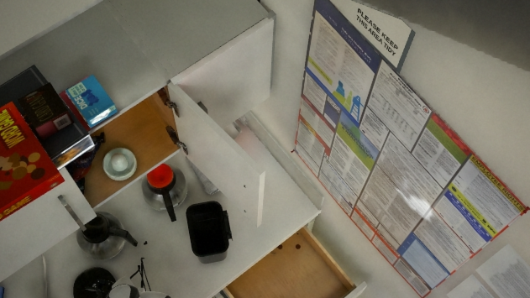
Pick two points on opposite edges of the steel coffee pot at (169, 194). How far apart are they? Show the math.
Physical size ≈ 17.4 cm
Endpoints: (152, 208), (179, 169)
Apparent size = √((179 - 152)² + (208 - 169)²) = 47 px
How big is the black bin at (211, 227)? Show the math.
Physical size ≈ 21.6 cm
Endpoints: (205, 202), (215, 261)
Apparent size = √((215 - 205)² + (261 - 202)²) = 60 px
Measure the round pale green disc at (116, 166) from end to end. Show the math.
Physical size ≈ 10.2 cm
Endpoints: (107, 176), (131, 151)
Apparent size = √((131 - 107)² + (176 - 151)²) = 35 px
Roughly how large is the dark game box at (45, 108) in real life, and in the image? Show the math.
Physical size ≈ 10.8 cm
Endpoints: (34, 90), (58, 131)
Apparent size = √((58 - 34)² + (131 - 90)²) = 48 px
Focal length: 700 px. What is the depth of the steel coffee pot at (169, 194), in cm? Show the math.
Depth = focal length × physical size / apparent size = 700 × 17.4 / 47 = 259.1 cm
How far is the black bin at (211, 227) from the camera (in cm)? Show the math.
Depth = focal length × physical size / apparent size = 700 × 21.6 / 60 = 252.0 cm
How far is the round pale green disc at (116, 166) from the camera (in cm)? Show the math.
Depth = focal length × physical size / apparent size = 700 × 10.2 / 35 = 204.0 cm
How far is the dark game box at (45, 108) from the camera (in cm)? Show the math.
Depth = focal length × physical size / apparent size = 700 × 10.8 / 48 = 157.5 cm
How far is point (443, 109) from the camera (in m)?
1.467
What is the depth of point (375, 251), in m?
2.415
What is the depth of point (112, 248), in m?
2.456
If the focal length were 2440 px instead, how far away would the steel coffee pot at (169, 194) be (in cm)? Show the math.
Depth = focal length × physical size / apparent size = 2440 × 17.4 / 47 = 903.3 cm
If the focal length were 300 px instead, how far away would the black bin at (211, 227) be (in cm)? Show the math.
Depth = focal length × physical size / apparent size = 300 × 21.6 / 60 = 108.0 cm
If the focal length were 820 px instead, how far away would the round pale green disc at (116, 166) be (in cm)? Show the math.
Depth = focal length × physical size / apparent size = 820 × 10.2 / 35 = 239.0 cm
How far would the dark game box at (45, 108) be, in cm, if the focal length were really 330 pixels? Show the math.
Depth = focal length × physical size / apparent size = 330 × 10.8 / 48 = 74.3 cm
